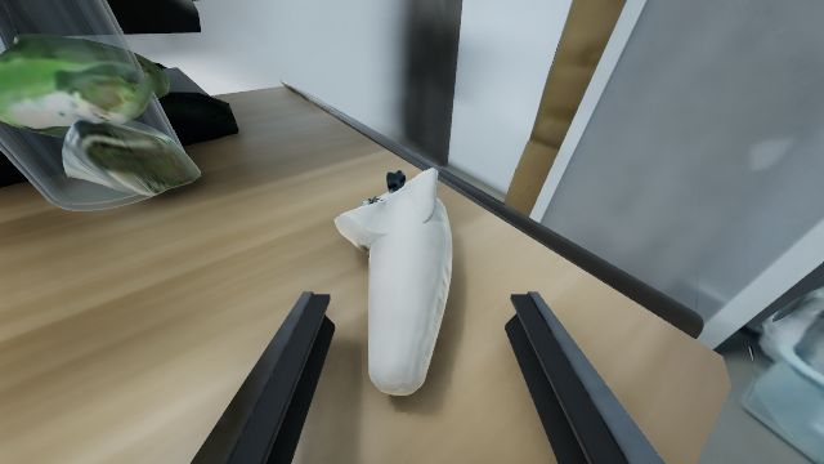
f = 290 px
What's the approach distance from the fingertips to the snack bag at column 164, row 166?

4.7 inches.

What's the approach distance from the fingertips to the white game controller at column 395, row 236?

0.5 inches.

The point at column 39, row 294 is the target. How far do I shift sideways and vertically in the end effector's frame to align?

Left by 8.5 inches; down by 0.6 inches.

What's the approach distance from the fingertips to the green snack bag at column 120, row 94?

4.2 inches.

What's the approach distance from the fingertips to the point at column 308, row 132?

10.7 inches.

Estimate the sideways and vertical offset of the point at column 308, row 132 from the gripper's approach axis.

Left by 5.4 inches; up by 1.8 inches.

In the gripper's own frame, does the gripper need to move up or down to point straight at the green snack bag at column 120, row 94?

Up.

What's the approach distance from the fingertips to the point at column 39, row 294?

0.7 inches.

